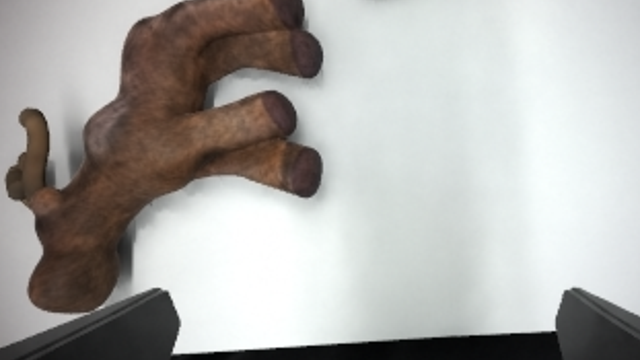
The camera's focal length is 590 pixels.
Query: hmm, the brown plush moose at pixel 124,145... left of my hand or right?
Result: left
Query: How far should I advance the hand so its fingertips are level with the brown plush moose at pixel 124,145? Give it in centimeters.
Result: 18.5
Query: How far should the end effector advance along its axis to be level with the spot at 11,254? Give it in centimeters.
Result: 18.8
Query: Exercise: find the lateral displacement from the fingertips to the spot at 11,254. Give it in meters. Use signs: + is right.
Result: -0.252
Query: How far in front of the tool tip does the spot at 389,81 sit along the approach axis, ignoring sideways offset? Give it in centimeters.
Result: 25.2
